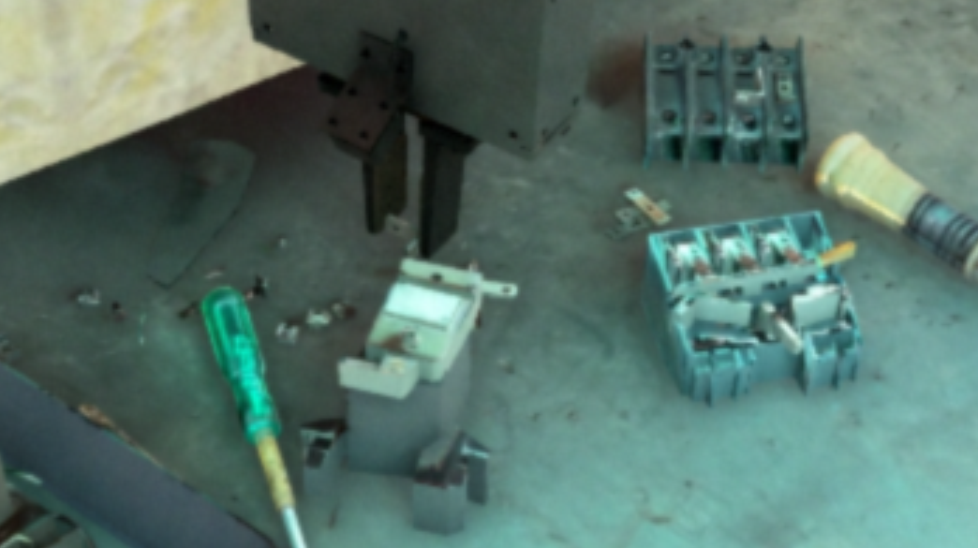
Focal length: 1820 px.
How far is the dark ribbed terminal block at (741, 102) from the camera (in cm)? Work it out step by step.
Real span: about 8.8 cm
Opposite edges: (640, 99), (808, 104)
Apparent span = sqrt((808 - 640)^2 + (104 - 99)^2) = 168 px
Distance = focal length * real span / apparent span = 1820 * 8.8 / 168 = 95.3 cm
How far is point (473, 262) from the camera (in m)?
0.878
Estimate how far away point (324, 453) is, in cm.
77.8
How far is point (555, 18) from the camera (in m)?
0.726
